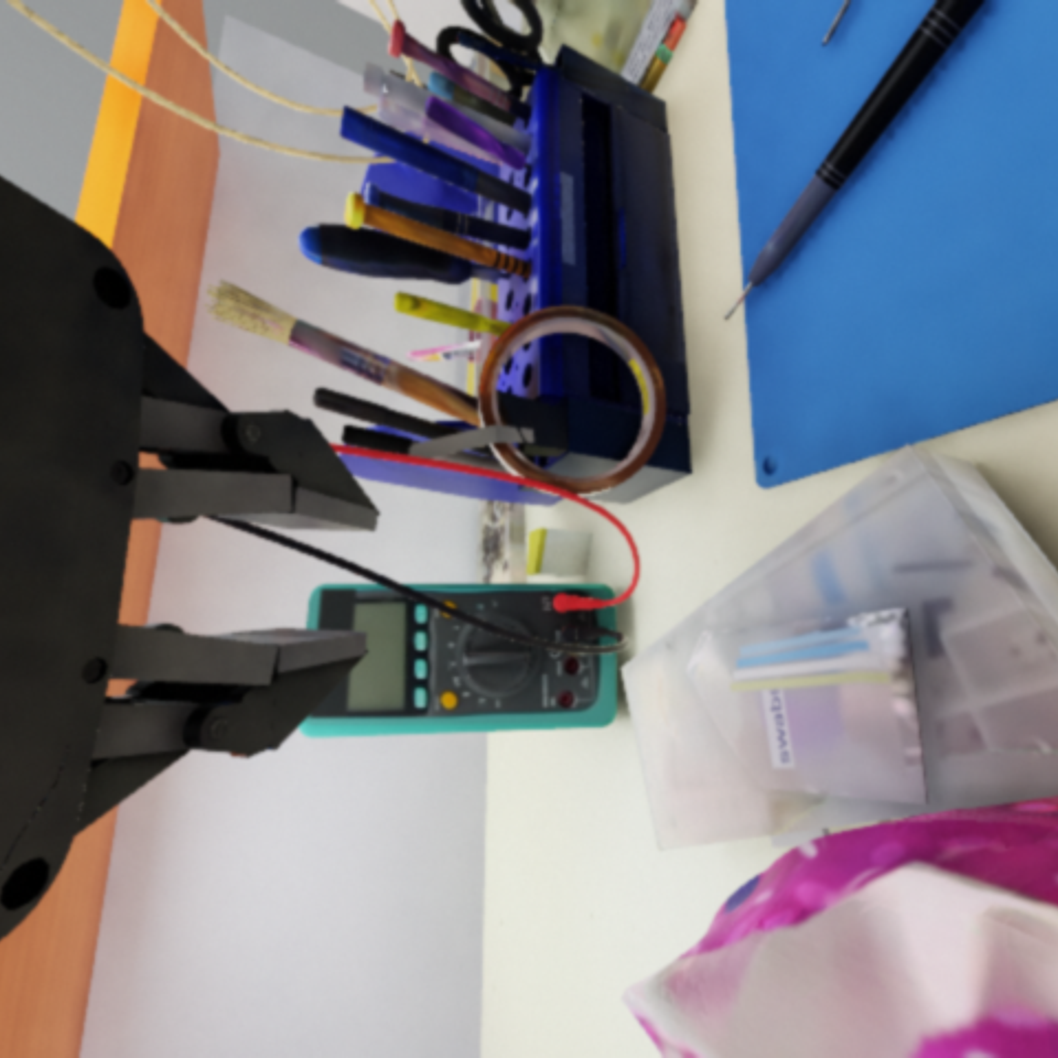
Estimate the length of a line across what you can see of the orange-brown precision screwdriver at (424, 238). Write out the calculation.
Actual size ≈ 8.6 cm
Edges: (346, 207), (522, 277)
Size in pixels = √((522 − 346)² + (277 − 207)²) = 189 px
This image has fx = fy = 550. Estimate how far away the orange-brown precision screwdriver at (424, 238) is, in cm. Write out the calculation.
Distance = focal length × actual size ÷ size in pixels = 550 × 8.6 ÷ 189 = 25.0 cm
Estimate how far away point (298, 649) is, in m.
0.125
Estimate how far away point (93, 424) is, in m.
0.065
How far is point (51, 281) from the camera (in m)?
0.061
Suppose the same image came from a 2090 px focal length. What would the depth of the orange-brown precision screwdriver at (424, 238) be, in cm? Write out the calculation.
Distance = focal length × actual size ÷ size in pixels = 2090 × 8.6 ÷ 189 = 95.1 cm
